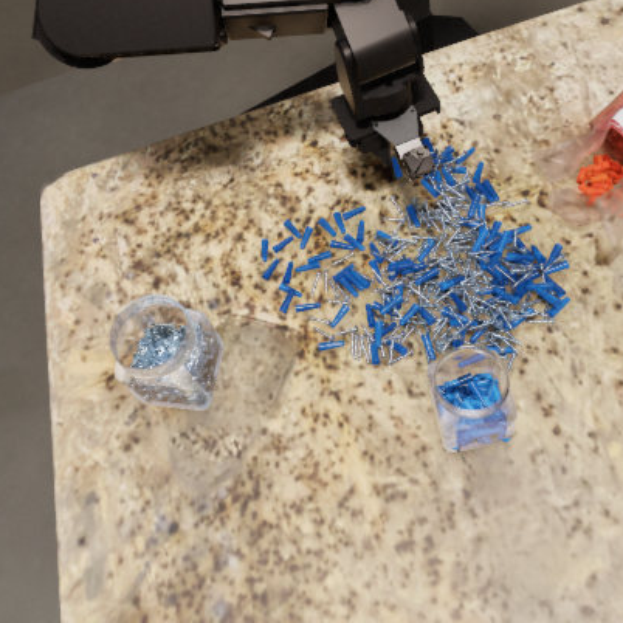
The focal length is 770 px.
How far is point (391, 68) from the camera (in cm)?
73.7
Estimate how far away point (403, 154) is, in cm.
75.8
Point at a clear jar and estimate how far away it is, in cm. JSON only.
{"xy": [194, 363], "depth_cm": 77.8}
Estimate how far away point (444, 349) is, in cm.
79.0
